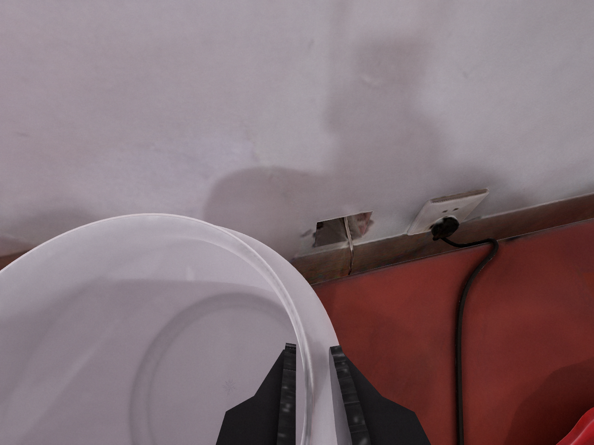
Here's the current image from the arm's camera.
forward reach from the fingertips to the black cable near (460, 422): 15.0 centimetres
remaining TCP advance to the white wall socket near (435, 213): 30.8 centimetres
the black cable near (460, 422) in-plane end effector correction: 14.4 centimetres right; 16.3 centimetres down
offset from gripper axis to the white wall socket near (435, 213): 18.3 centimetres right; 1.0 centimetres up
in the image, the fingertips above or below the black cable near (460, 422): above
